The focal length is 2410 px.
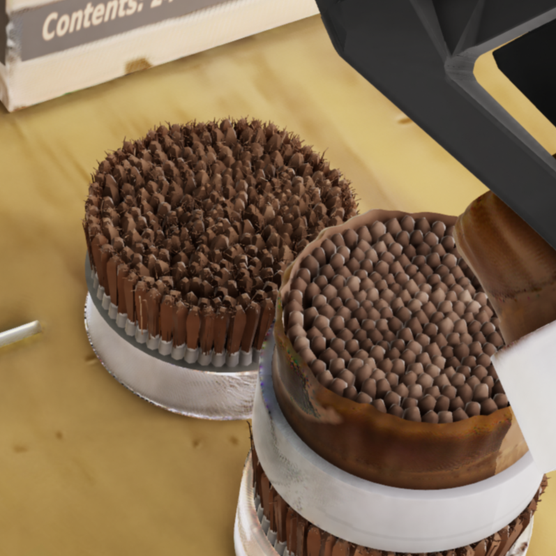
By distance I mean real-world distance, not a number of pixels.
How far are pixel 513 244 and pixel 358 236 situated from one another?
253 mm

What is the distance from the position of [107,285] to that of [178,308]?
0.109 ft

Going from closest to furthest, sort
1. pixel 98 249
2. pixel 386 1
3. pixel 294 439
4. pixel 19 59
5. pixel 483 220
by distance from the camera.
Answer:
pixel 386 1 < pixel 483 220 < pixel 294 439 < pixel 98 249 < pixel 19 59

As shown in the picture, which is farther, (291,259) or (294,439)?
(291,259)

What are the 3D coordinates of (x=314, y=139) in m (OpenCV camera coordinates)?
(0.012, -0.048, 0.829)

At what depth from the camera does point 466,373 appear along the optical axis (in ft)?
2.081

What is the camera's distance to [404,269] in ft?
2.167

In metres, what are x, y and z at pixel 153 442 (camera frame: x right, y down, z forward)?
(-0.038, 0.050, 0.733)

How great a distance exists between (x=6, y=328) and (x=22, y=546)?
8.4 cm

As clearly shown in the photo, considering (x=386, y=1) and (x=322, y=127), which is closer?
(x=386, y=1)

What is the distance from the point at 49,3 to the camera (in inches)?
31.02

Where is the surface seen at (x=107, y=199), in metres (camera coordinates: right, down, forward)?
(-0.052, -0.024, 0.730)

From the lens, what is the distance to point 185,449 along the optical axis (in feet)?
2.403

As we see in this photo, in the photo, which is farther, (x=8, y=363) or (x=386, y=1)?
(x=8, y=363)

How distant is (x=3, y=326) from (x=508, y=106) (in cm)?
20.6

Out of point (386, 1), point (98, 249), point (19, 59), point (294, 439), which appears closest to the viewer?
point (386, 1)

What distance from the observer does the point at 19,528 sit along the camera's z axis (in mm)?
706

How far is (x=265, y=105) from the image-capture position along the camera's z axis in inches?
32.98

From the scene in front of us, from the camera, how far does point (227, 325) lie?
2.330 ft

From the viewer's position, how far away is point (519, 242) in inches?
16.29

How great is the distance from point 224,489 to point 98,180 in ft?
0.334

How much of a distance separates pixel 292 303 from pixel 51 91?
208 mm

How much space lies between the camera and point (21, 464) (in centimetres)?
72.2
